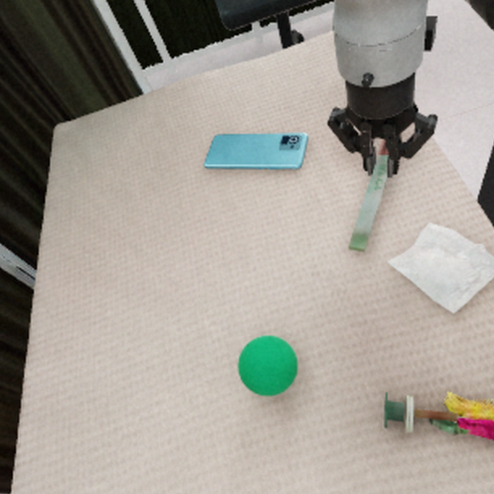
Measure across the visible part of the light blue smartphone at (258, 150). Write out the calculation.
Actual span ≈ 16.1 cm
Endpoints: (208, 150), (304, 150)
Span in the image = 304 − 208 = 96 px
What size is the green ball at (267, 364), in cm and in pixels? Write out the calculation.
Actual span ≈ 6.2 cm
Endpoints: (267, 336), (267, 397)
Span in the image = 397 − 336 = 61 px
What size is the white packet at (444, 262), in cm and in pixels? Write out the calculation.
Actual span ≈ 9.2 cm
Endpoints: (418, 239), (477, 290)
Span in the image = √((477 − 418)² + (290 − 239)²) = 78 px
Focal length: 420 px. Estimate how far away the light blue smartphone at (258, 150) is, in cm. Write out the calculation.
Distance = focal length × actual span ÷ span in the image = 420 × 16.1 ÷ 96 = 70.4 cm
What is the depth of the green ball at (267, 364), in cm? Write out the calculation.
Distance = focal length × actual span ÷ span in the image = 420 × 6.2 ÷ 61 = 42.7 cm
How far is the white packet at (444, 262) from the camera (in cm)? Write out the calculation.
Distance = focal length × actual span ÷ span in the image = 420 × 9.2 ÷ 78 = 49.5 cm
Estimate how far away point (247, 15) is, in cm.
135.2
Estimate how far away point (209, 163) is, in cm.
67.2
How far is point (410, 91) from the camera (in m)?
0.449
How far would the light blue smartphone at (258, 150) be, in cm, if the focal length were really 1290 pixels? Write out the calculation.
Distance = focal length × actual span ÷ span in the image = 1290 × 16.1 ÷ 96 = 216.3 cm
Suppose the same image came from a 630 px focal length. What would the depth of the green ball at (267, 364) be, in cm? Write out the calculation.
Distance = focal length × actual span ÷ span in the image = 630 × 6.2 ÷ 61 = 64.0 cm
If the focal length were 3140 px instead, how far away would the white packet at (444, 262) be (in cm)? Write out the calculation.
Distance = focal length × actual span ÷ span in the image = 3140 × 9.2 ÷ 78 = 370.4 cm
